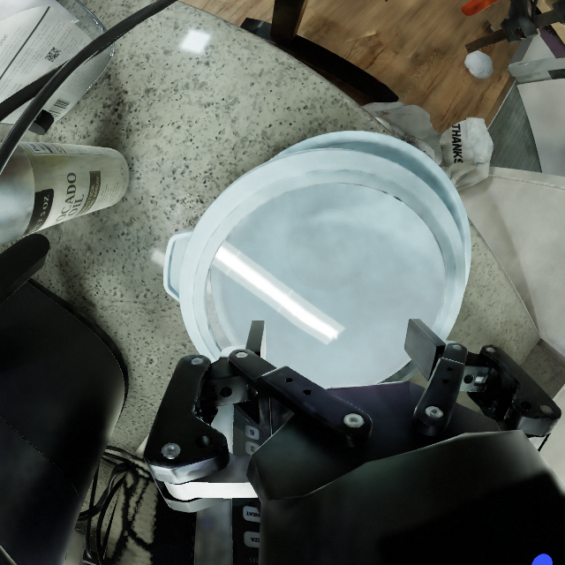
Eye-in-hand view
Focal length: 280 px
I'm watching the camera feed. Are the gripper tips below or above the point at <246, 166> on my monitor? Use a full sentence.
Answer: The gripper tips appear below the point at <246, 166> in the photo.
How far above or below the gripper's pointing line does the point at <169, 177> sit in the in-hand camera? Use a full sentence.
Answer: To line the gripper up with the point at <169, 177> in its own frame, it must move 100 millimeters up.
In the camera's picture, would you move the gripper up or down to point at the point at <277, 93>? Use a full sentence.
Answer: In this camera frame, the fingers aim at the point at <277, 93> once they move up.
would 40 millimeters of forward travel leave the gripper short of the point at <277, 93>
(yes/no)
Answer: yes
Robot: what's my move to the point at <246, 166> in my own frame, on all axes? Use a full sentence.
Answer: Reaching the point at <246, 166> means the fingers travel 63 millimeters left, 105 millimeters up and 70 millimeters forward.
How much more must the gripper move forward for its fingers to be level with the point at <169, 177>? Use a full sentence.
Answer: Along where the gripper points, the separation between its tips and the point at <169, 177> is 63 millimeters.
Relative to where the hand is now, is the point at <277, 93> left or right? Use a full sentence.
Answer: Relative to my fingers, the point at <277, 93> is on my left.
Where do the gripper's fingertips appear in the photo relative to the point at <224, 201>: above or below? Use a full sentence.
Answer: The gripper's fingertips appear below the point at <224, 201> in the photo.
